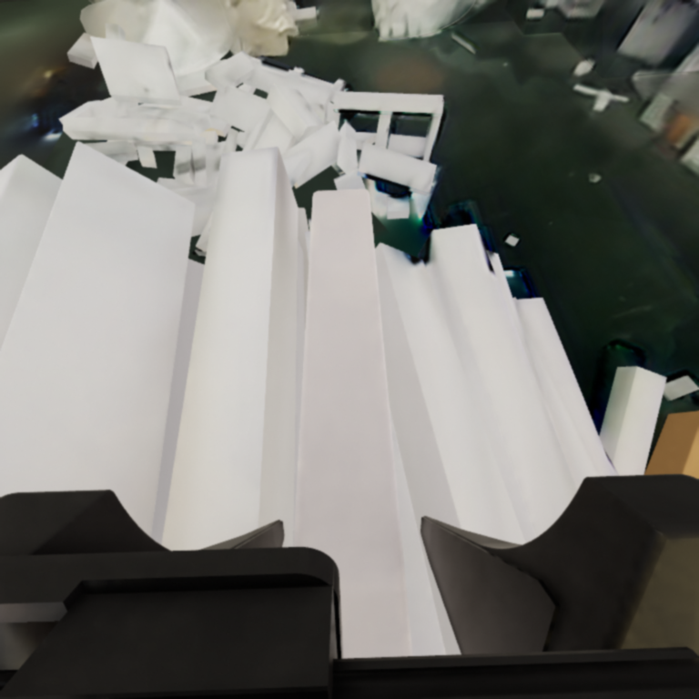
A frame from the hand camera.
Input: Find the distance between point [378, 110] and the camera. Use cm. Tell me briefly.
Output: I'd estimate 104.6 centimetres.
Input: What is the depth value of the long white foam bar located at [362, 519] in cm? Tell me briefly.
Output: The camera is 11.8 centimetres from the long white foam bar located at [362, 519].
Input: The foam scrap located at [674, 386] and the thick foam bar located at [207, 489]: which of them is farther from the lens? Tell me briefly.
Output: The foam scrap sits farther back.
Input: Compute the norm of the vector from the foam scrap located at [674, 386] to point [538, 196]. Use cm. Tell me briefly.
Output: My estimate is 86.7 centimetres.
Input: Estimate the camera's range to point [572, 171]. Use cm. Tell me briefly.
Output: Depth: 113.7 centimetres.
